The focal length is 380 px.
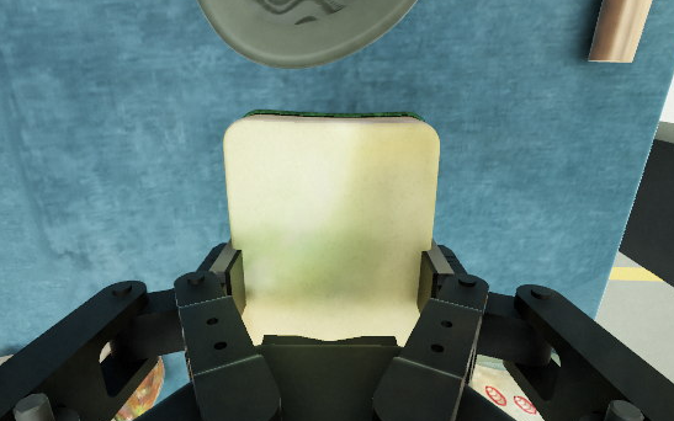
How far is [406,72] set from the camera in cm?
25.2

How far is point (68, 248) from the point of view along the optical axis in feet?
0.962

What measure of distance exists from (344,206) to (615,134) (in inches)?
9.69

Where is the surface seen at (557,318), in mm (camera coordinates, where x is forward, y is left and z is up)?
(93, -54, -27)

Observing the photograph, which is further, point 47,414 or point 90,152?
point 90,152

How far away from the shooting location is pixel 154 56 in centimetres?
24.6

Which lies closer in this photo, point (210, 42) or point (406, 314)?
point (406, 314)

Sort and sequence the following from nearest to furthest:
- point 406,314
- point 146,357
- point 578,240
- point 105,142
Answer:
point 146,357
point 406,314
point 105,142
point 578,240

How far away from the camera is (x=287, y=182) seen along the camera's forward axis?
0.124 meters

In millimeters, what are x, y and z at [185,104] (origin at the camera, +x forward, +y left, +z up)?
(257, 101, 71)

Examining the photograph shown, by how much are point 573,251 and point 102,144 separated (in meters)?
0.361

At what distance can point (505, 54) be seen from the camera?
0.250 m

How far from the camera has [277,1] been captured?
0.494ft

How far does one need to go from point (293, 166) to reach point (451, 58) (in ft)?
0.579

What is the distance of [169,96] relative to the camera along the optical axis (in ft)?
0.835

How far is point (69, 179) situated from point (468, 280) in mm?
286

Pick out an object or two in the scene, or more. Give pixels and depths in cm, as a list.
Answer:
- stick (620, 17): 22.4 cm

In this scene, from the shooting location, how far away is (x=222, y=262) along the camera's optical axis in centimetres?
12.2
